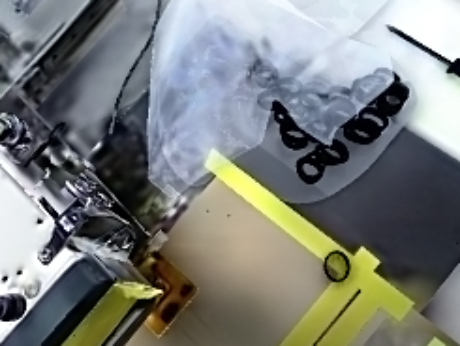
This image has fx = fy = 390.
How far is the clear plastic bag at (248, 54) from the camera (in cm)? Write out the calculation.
True span ≈ 32.2 cm
Edges: (152, 50), (397, 62)
Span in the image = √((397 - 152)² + (62 - 50)²) = 245 px
Distance from the camera = focal length · true span / span in the image = 390 · 32.2 / 245 = 51.3 cm
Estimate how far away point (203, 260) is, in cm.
51.6
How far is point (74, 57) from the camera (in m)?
0.622
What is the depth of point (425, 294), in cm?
44.7
